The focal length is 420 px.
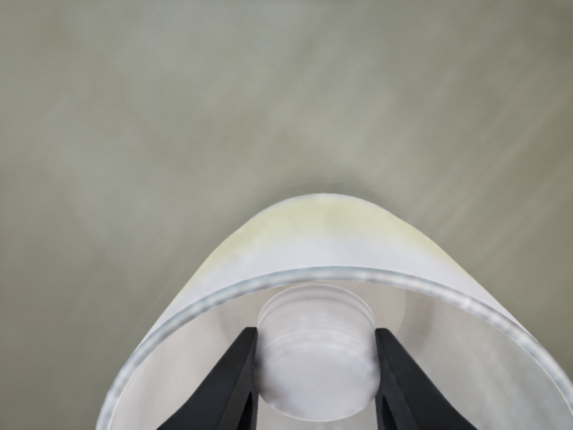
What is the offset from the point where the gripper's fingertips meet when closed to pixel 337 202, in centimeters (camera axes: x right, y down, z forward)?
(0.7, -3.7, 1.0)

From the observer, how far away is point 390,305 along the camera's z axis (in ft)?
0.503

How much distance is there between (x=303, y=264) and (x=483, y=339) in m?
0.073

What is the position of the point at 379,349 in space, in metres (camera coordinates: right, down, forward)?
(0.021, 0.031, 0.097)

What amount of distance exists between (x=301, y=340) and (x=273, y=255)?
2.6 cm

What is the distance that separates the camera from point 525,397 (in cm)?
9.2

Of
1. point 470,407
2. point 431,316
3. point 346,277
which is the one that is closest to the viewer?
point 346,277

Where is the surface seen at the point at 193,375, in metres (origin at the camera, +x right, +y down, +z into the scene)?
(-0.029, 0.050, 0.131)

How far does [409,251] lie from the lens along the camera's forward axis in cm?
7.8

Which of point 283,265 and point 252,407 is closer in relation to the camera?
point 283,265

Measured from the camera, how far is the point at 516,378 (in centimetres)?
9.6

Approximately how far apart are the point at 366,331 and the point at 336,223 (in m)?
0.028

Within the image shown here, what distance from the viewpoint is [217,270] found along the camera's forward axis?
0.265ft

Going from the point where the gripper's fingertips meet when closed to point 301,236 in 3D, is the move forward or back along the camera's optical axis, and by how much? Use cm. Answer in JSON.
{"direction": "back", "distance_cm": 2.5}

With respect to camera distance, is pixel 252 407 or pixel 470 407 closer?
pixel 252 407

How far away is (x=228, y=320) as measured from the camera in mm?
157

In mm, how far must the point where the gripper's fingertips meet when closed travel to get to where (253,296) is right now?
52

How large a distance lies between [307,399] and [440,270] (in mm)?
48

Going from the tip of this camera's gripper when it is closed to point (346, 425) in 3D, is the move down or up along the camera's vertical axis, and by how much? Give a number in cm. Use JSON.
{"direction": "down", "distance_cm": 4.2}

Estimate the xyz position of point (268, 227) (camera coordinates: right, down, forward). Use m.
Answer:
(-0.004, 0.003, 0.099)

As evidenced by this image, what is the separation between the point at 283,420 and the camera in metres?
0.150

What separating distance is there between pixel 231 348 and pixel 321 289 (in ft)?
0.083

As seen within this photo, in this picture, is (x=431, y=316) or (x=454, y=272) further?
(x=431, y=316)

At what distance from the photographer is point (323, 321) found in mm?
94

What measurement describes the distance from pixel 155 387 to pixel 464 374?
89 millimetres

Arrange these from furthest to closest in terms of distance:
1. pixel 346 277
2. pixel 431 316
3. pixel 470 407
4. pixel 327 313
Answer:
pixel 431 316 > pixel 470 407 > pixel 327 313 > pixel 346 277

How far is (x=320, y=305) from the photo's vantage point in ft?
0.322
